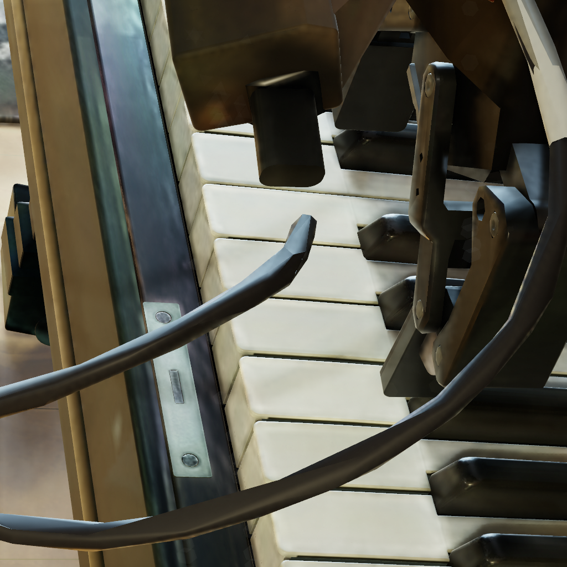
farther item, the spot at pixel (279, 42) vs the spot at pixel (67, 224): spot at pixel (67, 224)
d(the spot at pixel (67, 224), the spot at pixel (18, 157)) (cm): 107
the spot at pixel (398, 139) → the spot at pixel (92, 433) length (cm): 13
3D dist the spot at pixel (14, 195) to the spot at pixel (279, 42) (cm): 123
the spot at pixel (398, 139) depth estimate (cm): 68
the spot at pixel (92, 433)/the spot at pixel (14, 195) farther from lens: spot at pixel (14, 195)
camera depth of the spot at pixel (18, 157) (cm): 177
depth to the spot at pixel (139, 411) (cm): 61
